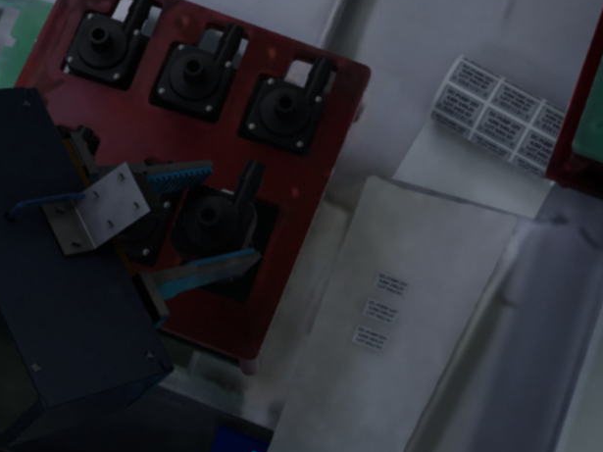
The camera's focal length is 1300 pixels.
How far off is the black pump at pixel (297, 119) from whoever took this picture (centimetres)? It's 78.5 cm away.
Who is nearer to the camera, the white label roll at pixel (490, 146) or the spot at (104, 267)? The closer one is the spot at (104, 267).
how about the backing paper at pixel (391, 226), is it farther than 200 cm from the camera no
What's the camera depth reading for the printed label at pixel (377, 309) (centimetres)? I'd say 88.6 cm.
How far is the spot at (326, 419) from where the picture was taken (centimetres)? The spot at (326, 419) sits about 86.5 cm away.
Is the separation between the spot at (96, 54) and the camera under 200 cm? yes
